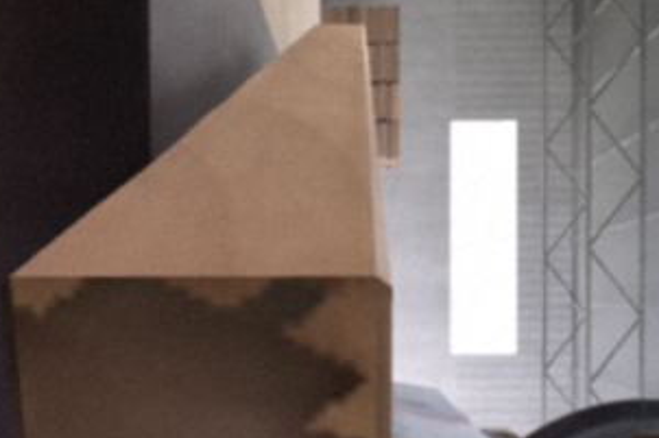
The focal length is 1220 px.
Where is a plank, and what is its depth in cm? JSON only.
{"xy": [249, 338], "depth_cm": 6.8}
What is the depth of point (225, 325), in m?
0.067
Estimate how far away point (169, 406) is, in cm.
6.9
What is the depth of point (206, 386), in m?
0.069
